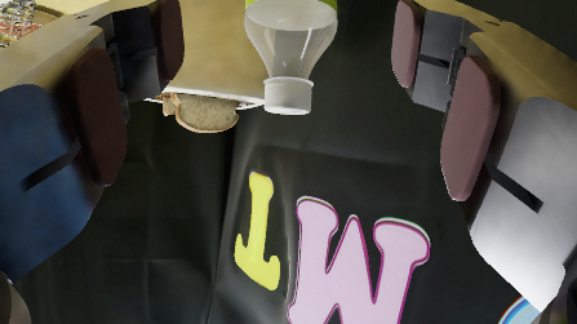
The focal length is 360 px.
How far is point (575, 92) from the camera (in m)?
0.04
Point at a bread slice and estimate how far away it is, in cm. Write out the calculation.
Position in the image: (205, 119)
Edges: (176, 111), (237, 119)
Span in the image = sqrt((237 - 176)^2 + (119 - 111)^2) = 62 px
Real span ≈ 8.8 cm
Distance = focal length * real span / span in the image = 360 * 8.8 / 62 = 51.1 cm
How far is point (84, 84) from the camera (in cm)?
6.4
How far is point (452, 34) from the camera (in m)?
0.10
